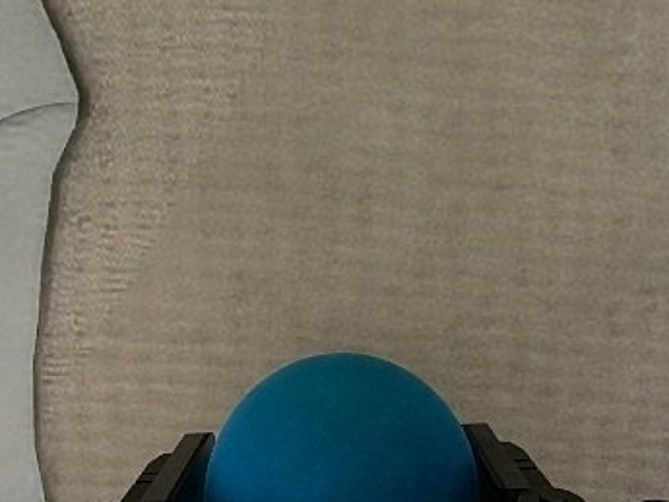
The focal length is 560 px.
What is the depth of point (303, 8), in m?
0.193
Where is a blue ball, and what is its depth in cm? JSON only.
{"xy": [318, 497], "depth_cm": 10.4}
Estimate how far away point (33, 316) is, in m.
0.200
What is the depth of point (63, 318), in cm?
20.3
